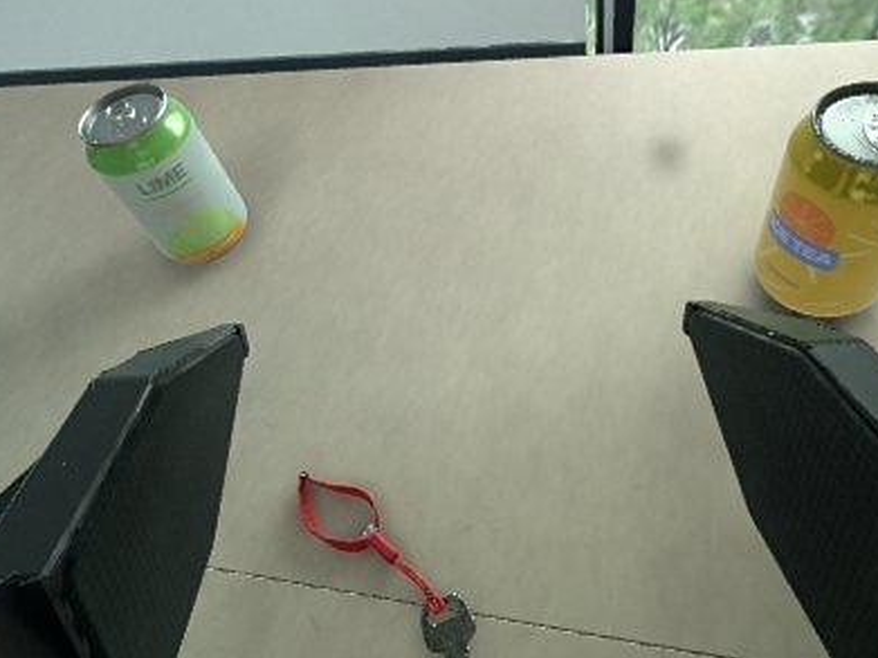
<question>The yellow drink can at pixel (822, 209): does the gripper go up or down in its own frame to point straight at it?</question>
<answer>For pointing at the yellow drink can at pixel (822, 209), the required vertical shift in the end effector's frame is down.</answer>
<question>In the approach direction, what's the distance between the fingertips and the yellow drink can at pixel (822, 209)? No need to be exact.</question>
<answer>Around 18 cm to go.</answer>
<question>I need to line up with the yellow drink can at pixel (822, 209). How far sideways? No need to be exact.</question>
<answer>Roughly 17 cm to the right.</answer>
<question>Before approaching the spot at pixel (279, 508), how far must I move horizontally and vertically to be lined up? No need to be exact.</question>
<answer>Needs 8 cm to the left and 22 cm down to point at the spot at pixel (279, 508).</answer>
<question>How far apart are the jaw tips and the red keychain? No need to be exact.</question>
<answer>Around 25 cm to the red keychain.</answer>
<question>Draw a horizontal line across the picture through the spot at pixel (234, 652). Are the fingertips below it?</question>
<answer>No.</answer>
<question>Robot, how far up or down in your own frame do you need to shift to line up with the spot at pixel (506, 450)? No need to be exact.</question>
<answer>Approximately 19 cm down.</answer>
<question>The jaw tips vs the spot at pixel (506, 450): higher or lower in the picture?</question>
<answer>In the picture, the jaw tips appear higher than the spot at pixel (506, 450).</answer>
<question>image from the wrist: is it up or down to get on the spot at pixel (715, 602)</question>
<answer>In the picture, down.</answer>
